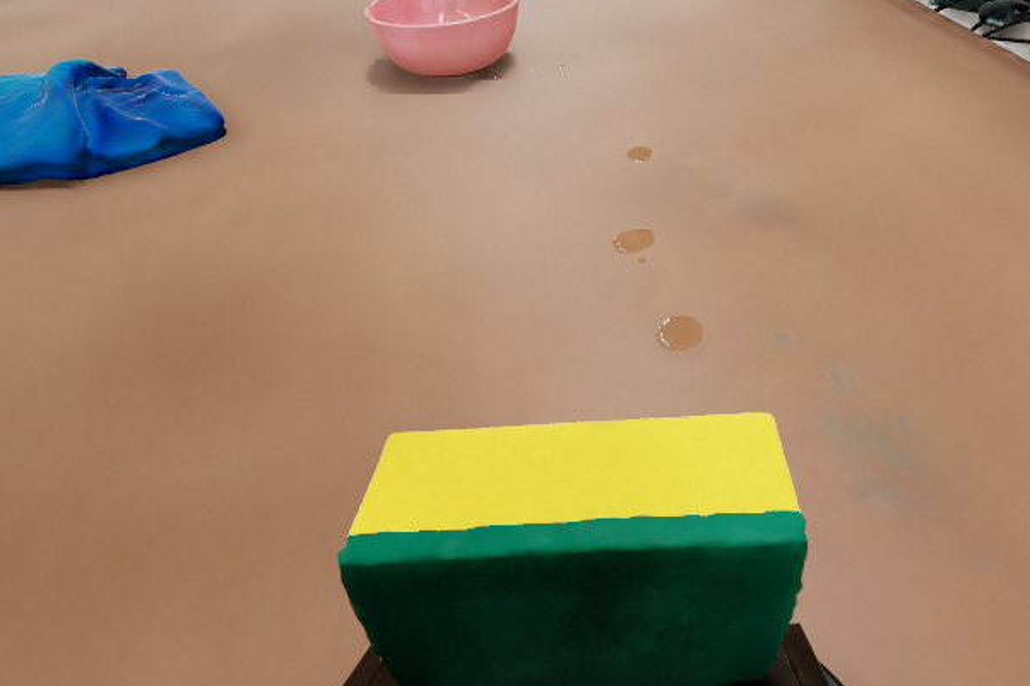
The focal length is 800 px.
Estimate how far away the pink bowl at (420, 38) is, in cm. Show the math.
Actual span ≈ 12.1 cm
Edges: (372, 29), (515, 29)
Span in the image = 515 - 372 = 143 px
Distance from the camera = focal length · actual span / span in the image = 800 · 12.1 / 143 = 67.7 cm
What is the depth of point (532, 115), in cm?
64.1
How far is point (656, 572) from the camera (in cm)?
11.6
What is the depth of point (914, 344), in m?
0.394
